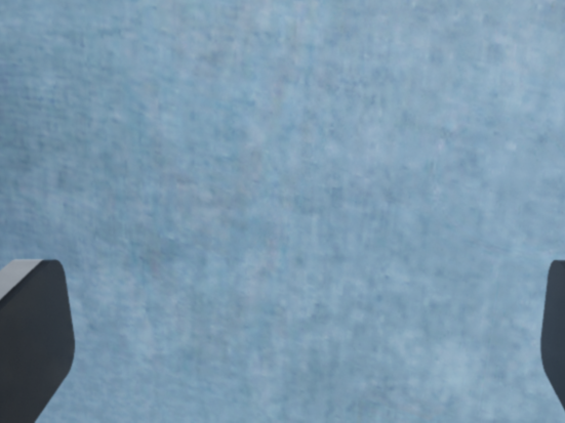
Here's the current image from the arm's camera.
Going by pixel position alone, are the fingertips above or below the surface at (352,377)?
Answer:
Above.
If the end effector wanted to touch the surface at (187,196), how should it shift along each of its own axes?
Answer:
Left: 0.088 meters, down: 0.071 meters, forward: 0.273 meters.
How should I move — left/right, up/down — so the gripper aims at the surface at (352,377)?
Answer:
Right: 0.014 meters, down: 0.198 meters.
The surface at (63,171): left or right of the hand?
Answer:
Left.
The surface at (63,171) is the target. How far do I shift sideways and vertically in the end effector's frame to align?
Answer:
Left: 0.164 meters, down: 0.056 meters.
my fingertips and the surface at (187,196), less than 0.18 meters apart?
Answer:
Nope.
